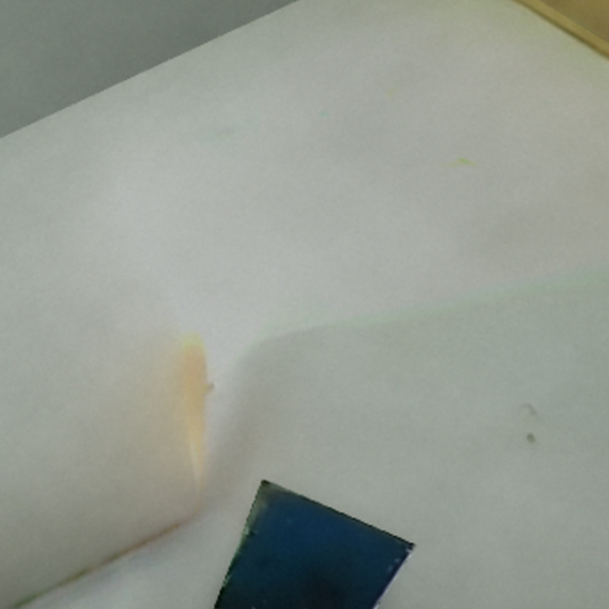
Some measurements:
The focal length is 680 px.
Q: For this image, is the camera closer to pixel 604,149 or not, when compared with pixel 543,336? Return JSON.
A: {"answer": false}
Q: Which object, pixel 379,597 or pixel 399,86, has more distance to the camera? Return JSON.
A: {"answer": "pixel 399,86"}
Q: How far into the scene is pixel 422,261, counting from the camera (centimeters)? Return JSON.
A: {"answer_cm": 27}
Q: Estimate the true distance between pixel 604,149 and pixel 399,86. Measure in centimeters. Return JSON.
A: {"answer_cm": 12}
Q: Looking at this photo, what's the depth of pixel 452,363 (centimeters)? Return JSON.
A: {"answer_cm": 24}
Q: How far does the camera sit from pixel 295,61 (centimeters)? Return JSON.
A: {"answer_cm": 40}
